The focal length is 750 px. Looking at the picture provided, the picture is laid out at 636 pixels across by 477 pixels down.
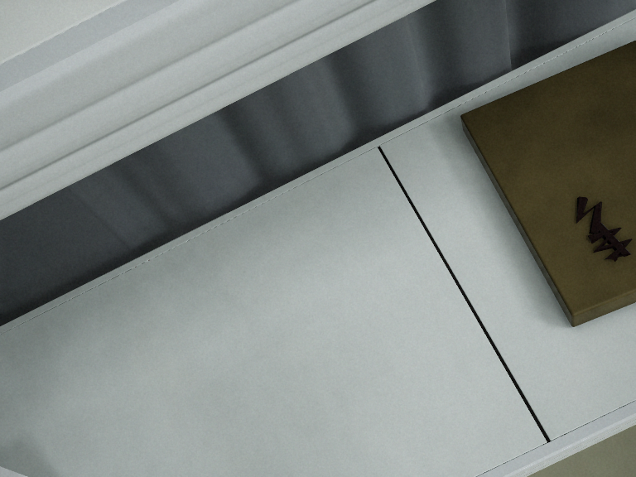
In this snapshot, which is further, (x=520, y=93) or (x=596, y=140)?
(x=520, y=93)

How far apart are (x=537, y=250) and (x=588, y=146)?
16.1cm

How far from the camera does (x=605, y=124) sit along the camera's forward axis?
961mm

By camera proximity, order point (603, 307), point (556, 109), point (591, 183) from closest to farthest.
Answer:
point (603, 307), point (591, 183), point (556, 109)

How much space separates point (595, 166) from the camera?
3.073 feet

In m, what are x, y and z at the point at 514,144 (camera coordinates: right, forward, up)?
(0.258, 0.985, 0.123)

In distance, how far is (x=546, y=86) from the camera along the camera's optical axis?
101.6 cm

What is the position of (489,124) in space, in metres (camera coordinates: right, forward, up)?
(0.230, 1.011, 0.153)

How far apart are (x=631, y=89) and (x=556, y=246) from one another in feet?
0.822

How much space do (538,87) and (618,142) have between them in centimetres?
13.7

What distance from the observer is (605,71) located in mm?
1001

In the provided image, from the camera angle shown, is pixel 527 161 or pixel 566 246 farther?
pixel 527 161

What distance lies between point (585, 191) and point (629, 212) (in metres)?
0.058

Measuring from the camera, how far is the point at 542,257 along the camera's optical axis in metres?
0.896

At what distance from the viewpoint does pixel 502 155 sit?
982 millimetres

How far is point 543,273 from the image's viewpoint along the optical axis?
2.997ft

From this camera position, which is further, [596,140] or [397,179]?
[397,179]

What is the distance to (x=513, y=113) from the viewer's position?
1.009 metres

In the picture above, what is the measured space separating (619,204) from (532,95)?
0.202m

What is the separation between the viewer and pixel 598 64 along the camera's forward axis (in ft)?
3.315

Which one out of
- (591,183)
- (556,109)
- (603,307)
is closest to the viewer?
(603,307)

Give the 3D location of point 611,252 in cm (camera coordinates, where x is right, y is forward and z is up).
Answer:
(34.2, 87.6, -1.6)

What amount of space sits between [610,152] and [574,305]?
0.215m
